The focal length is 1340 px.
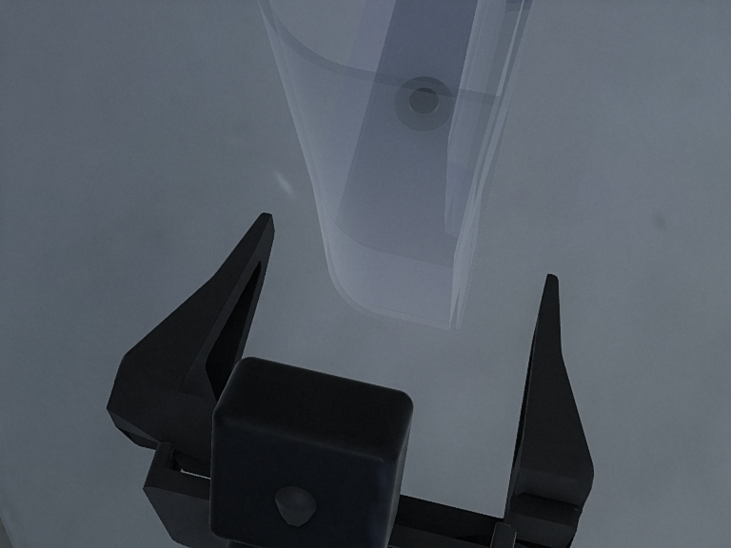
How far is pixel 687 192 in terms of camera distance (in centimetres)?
54.3

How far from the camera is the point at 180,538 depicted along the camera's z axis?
41.1cm

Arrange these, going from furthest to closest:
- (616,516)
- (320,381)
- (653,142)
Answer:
(653,142)
(616,516)
(320,381)

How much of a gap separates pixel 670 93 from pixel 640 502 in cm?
17.0

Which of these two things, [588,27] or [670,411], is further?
[588,27]

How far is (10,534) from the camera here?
520mm

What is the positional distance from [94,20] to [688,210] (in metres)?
0.264

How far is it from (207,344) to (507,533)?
10.2 centimetres

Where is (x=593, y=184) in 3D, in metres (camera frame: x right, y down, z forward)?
(0.093, -0.037, 0.545)

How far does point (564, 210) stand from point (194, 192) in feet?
0.500

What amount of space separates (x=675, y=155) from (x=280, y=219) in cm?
16.4

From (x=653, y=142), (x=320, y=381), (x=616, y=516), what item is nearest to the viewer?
(x=320, y=381)

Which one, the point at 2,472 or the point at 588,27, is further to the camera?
the point at 588,27

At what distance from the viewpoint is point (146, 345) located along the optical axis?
38.1cm

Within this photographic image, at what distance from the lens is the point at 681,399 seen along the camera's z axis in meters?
0.519

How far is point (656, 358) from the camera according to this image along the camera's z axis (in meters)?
0.524

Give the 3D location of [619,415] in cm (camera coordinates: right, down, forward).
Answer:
(9.8, 5.5, 51.8)

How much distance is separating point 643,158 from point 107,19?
236mm

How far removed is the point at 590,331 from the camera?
1.733 feet

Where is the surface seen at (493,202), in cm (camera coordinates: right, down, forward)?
(5.2, -2.9, 54.5)

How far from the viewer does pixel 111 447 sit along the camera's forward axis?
52.4 cm

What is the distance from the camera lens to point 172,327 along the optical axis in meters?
0.387
